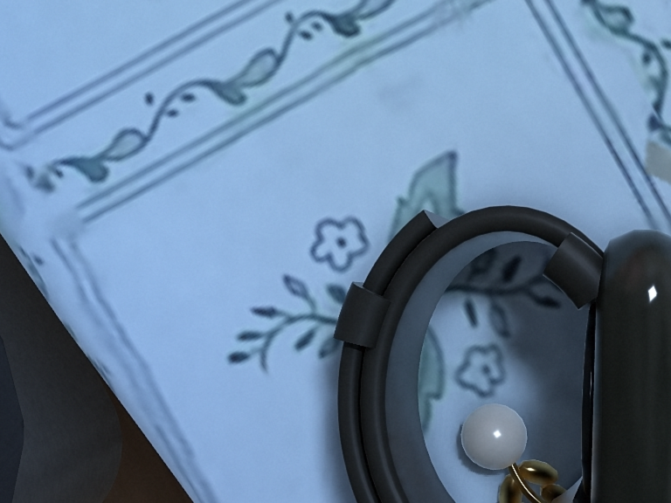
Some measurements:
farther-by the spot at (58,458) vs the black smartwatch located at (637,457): 34.4 centimetres.
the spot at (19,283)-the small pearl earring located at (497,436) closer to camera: The small pearl earring located at (497,436).
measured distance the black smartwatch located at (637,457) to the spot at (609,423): 0.5 centimetres.
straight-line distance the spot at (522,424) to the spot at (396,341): 2.5 centimetres.
